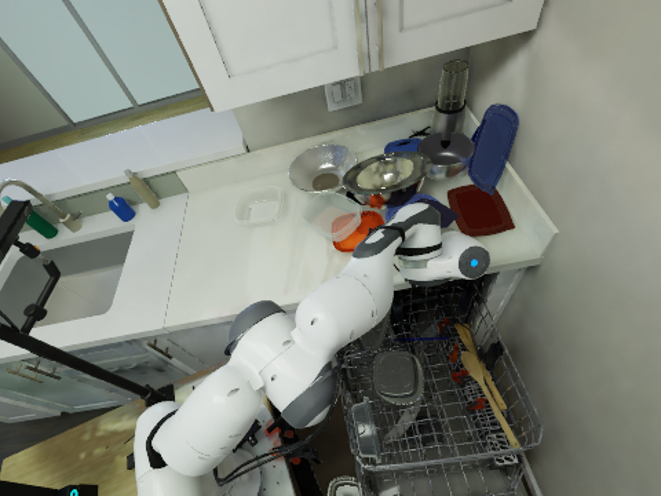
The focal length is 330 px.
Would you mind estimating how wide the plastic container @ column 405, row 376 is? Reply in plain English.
16.1 centimeters or so.

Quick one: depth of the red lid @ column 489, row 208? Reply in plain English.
Maybe 102.8 centimeters.

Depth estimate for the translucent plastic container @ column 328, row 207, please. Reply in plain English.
Its depth is about 119.5 centimeters.

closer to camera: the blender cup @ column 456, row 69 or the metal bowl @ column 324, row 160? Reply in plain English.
The blender cup, by the look of it.

